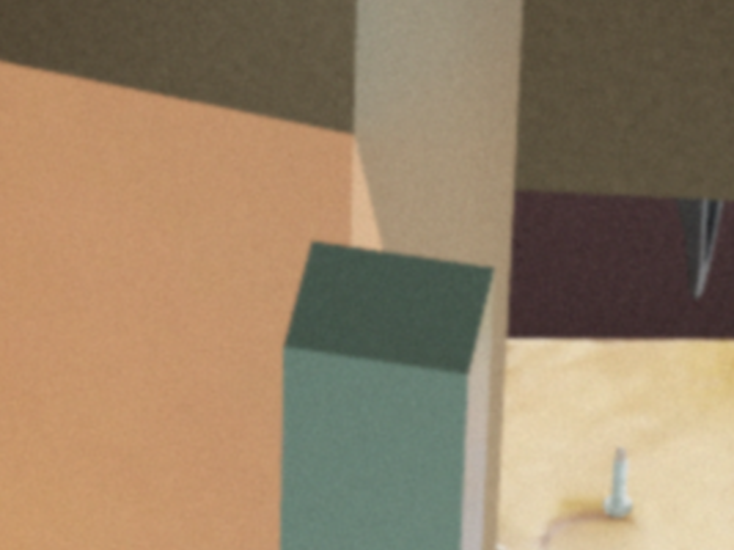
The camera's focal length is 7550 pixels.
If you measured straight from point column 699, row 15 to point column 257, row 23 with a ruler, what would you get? Best guess: 0.35 m.
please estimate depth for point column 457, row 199 I'd say 2.15 m.
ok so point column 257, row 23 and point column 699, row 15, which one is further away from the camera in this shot That would be point column 257, row 23.
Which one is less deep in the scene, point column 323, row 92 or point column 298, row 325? Looks like point column 298, row 325.
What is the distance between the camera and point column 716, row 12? Approximately 2.00 m.
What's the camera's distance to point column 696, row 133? It's about 2.03 m away.
